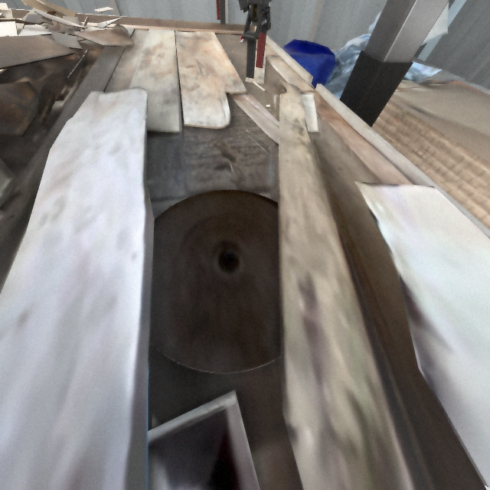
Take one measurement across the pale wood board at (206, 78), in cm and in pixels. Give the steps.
Real size ≈ 20.0 cm
Opposite edges: (180, 81), (238, 75)
Size in pixels = sqrt((238 - 180)^2 + (81 - 75)^2) = 58 px
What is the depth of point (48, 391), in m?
0.12
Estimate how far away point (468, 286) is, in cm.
16.6
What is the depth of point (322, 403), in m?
0.13
